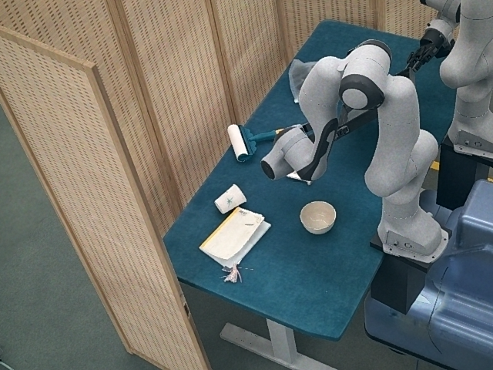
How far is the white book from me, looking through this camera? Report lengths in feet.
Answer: 8.2
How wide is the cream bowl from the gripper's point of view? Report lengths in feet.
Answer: 0.4
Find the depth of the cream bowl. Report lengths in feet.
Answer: 8.2
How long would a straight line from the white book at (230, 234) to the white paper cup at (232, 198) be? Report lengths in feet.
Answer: 0.4
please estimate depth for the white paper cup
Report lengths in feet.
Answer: 8.4
